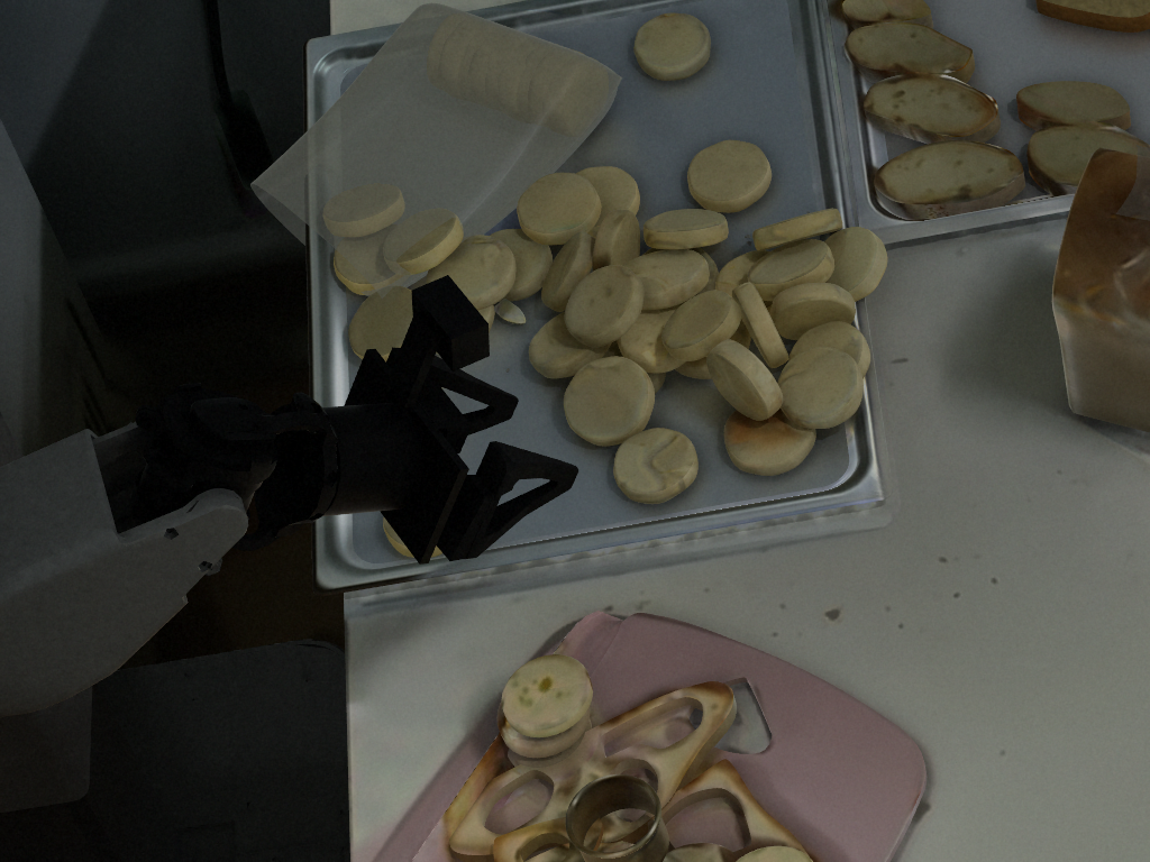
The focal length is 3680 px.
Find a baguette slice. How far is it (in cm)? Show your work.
Location: (957, 112)
Endpoints: (863, 108), (998, 108)
Apparent span = 998 - 863 = 135 px
Physical span ≈ 8.5 cm
Distance = focal length × physical span / apparent span = 3680 × 8.5 / 135 = 231.7 cm
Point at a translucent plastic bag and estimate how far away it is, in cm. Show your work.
Location: (407, 153)
Endpoints: (335, 250), (535, 37)
Apparent span = √((535 - 335)² + (250 - 37)²) = 292 px
Physical span ≈ 19.2 cm
Distance = focal length × physical span / apparent span = 3680 × 19.2 / 292 = 242.0 cm
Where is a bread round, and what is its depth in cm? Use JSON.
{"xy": [809, 402], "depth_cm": 216.9}
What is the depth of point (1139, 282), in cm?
204.8
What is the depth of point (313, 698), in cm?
279.3
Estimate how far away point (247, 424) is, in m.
1.86
